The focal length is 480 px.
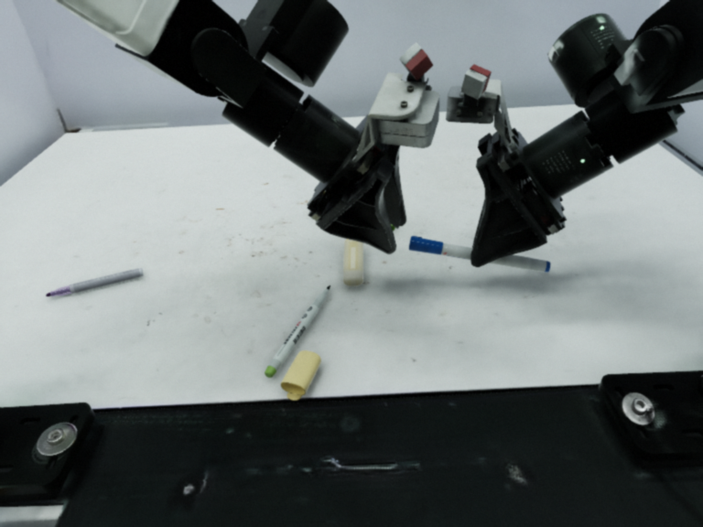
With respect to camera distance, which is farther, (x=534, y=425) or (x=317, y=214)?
(x=317, y=214)

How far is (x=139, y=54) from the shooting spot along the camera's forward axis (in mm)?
322

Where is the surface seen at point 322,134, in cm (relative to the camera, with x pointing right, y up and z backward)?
(-2.4, 10.8, -40.2)

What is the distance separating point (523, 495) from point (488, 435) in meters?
0.052

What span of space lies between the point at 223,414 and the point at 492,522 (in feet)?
0.745

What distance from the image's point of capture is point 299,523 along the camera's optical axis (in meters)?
0.332

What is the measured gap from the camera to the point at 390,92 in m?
0.359

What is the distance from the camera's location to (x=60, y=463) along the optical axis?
35.1cm

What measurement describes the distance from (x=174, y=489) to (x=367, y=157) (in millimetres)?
295

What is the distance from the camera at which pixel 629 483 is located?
343mm

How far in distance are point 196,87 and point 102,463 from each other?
0.977ft

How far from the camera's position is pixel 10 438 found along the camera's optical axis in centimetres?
37.0

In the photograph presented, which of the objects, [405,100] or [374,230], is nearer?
[405,100]

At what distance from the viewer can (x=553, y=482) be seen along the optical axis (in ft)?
1.137

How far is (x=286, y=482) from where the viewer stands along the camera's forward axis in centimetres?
35.8

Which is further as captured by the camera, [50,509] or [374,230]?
[374,230]

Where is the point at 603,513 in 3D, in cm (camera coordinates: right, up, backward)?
(17.2, -17.1, -32.7)

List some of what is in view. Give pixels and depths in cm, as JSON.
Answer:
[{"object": "grey pen", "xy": [62, 290], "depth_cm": 55.0}, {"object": "white pen", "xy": [276, 363], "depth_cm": 44.2}, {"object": "yellow pen cap", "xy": [296, 382], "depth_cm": 41.2}, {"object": "highlighter pen", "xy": [351, 245], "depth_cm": 58.2}, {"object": "blue pen cap", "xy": [417, 245], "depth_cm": 51.5}]
